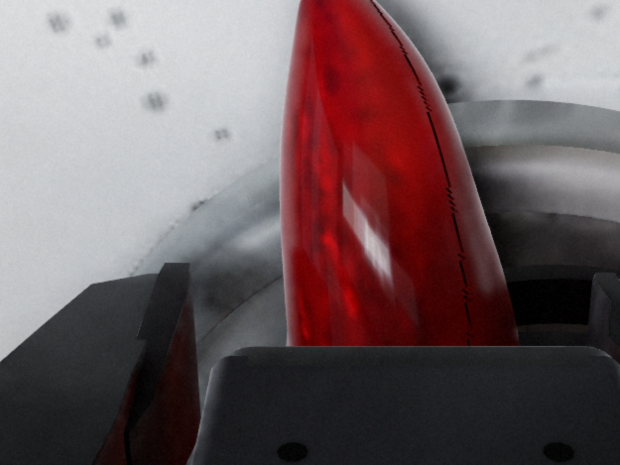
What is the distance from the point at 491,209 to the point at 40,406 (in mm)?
68

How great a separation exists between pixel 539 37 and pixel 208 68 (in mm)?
45

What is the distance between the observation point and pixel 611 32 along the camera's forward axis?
160 millimetres

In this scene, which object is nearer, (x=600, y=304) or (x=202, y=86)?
(x=600, y=304)

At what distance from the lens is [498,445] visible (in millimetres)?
72

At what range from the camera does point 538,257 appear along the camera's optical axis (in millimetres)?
170

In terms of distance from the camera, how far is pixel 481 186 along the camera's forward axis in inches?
6.14

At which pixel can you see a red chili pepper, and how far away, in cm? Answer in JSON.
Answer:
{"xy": [372, 157], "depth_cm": 13.0}

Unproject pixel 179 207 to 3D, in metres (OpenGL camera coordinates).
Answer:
(-0.019, 0.004, -0.173)

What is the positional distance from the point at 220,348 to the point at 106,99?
0.040 metres

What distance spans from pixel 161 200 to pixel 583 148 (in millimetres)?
60

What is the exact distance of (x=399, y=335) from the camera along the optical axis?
0.432 ft

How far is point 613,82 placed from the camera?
16.3 cm

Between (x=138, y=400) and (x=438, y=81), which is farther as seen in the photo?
(x=438, y=81)

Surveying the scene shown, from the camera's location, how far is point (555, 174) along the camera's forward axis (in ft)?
0.509

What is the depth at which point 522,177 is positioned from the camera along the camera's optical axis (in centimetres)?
15.5

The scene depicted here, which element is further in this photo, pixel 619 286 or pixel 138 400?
pixel 619 286

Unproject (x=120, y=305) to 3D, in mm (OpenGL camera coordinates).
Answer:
(-22, -9, -140)
